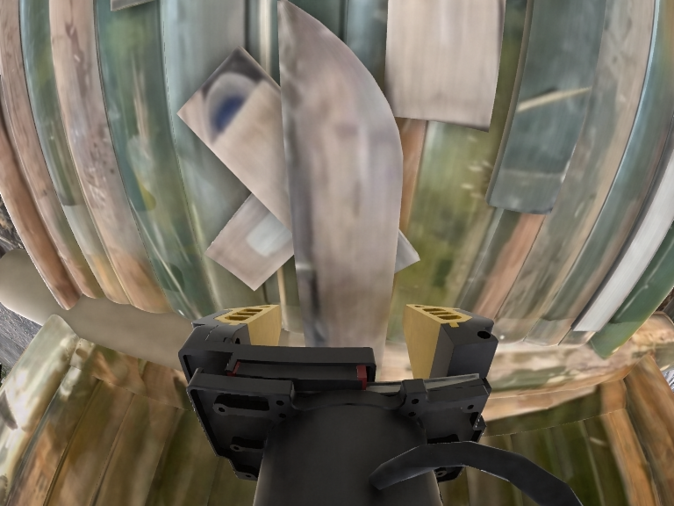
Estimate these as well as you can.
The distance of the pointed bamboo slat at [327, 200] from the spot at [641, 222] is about 9.0 in.
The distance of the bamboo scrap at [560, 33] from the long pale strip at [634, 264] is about 7.7 in.
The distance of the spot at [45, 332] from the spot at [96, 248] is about 6.5 in.
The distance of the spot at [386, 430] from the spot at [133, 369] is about 11.7 in.
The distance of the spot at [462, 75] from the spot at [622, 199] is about 6.1 in.
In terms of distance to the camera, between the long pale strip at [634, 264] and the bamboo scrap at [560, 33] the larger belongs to the long pale strip.
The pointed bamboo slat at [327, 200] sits 5.6 in from the camera.
